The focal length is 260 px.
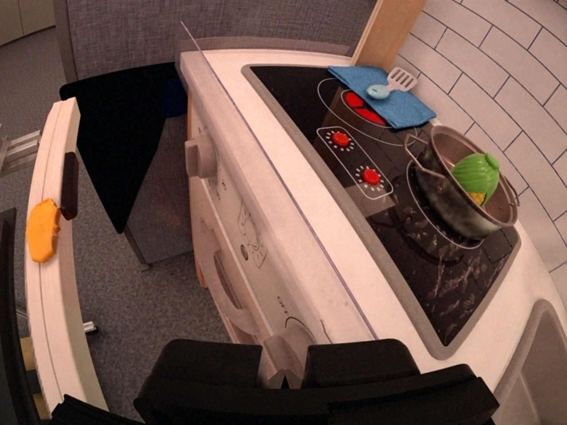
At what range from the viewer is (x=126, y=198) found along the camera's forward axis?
0.446m

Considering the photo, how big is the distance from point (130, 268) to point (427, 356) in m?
0.790

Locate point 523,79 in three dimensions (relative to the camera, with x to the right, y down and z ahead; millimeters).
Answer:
(254, -142, 167)

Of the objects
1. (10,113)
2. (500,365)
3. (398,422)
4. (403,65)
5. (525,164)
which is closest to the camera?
(398,422)

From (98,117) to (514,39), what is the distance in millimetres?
527

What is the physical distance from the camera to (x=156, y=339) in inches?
23.41

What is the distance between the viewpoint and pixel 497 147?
0.733 ft

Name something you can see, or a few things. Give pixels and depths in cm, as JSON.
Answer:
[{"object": "oven knob", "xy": [207, 163], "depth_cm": 21.2}, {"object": "spatula", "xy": [377, 90], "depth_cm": 22.4}, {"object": "blue cloth", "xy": [404, 112], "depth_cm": 24.0}, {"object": "metal pot", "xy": [450, 201], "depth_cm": 14.9}]

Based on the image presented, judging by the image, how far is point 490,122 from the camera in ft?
0.729

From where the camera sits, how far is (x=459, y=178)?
0.158 meters

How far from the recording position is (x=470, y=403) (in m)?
0.026

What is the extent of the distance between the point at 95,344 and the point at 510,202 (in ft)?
2.892

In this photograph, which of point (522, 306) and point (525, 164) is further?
point (525, 164)

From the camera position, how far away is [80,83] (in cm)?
23.2

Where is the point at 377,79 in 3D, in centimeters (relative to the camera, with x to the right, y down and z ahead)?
(11.1, -15.8, 27.0)

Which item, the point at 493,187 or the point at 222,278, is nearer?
the point at 493,187

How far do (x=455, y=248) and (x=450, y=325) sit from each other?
0.058 m

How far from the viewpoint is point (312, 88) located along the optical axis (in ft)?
0.720
